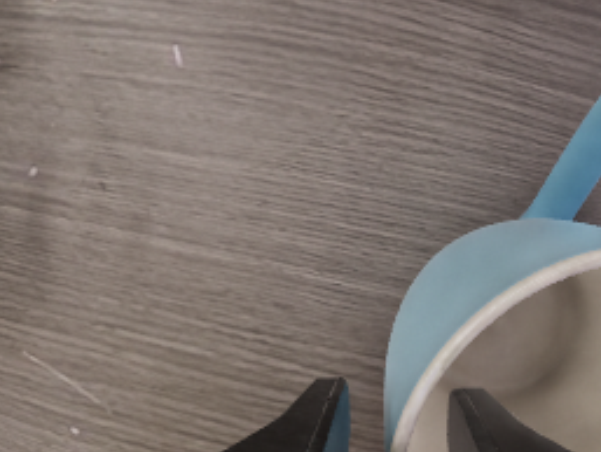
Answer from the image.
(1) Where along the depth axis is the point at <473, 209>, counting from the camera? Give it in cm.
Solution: around 18.4 centimeters
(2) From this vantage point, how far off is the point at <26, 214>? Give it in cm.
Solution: around 20.3 centimeters
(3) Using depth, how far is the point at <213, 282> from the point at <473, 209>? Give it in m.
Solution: around 0.092 meters
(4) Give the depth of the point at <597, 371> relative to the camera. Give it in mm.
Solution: around 161 millimeters
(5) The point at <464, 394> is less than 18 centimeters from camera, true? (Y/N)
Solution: Y
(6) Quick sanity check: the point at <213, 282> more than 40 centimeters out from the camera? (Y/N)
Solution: N
